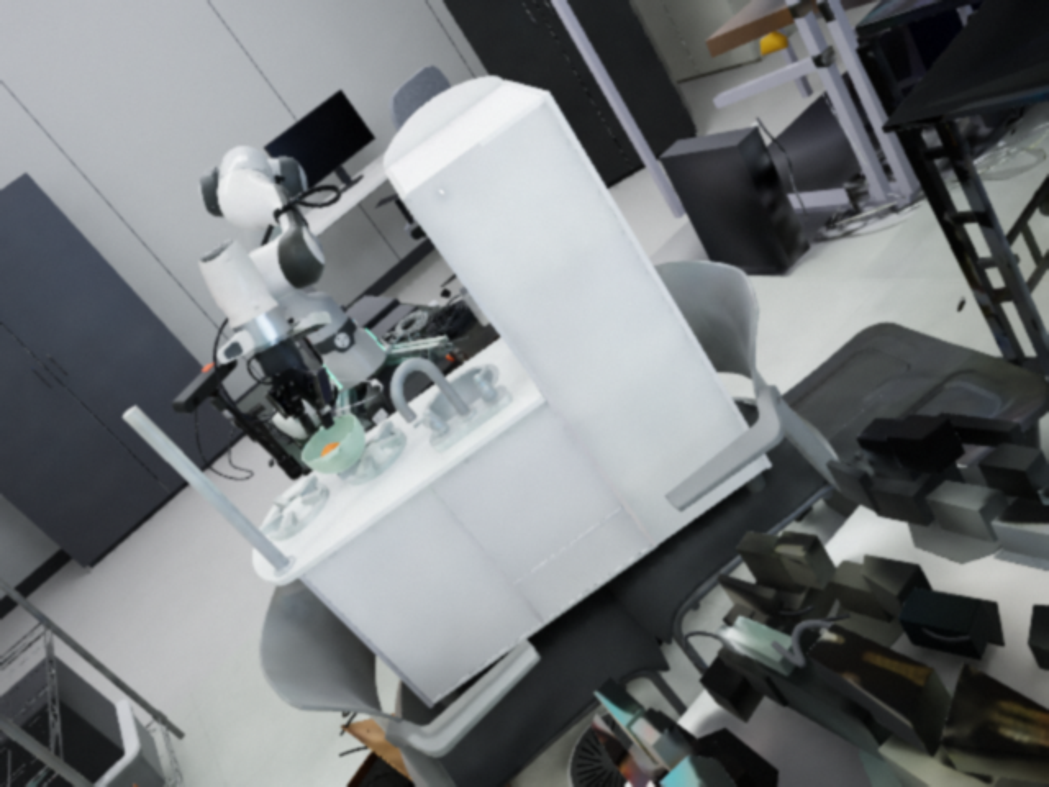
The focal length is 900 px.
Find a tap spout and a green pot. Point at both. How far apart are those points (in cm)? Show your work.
Tap spout: pixel (448, 392), depth ~ 146.9 cm
Green pot: pixel (345, 453), depth ~ 154.8 cm
Difference in the image plane ~ 21.1 cm
Depth difference = 154.8 - 146.9 = 7.9 cm
Distance = sqrt(difference in the image plane**2 + depth difference**2) = sqrt(21.1**2 + 7.9**2) = 22.5 cm
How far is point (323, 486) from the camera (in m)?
1.620
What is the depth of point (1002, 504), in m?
1.049
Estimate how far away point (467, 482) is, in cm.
147.8
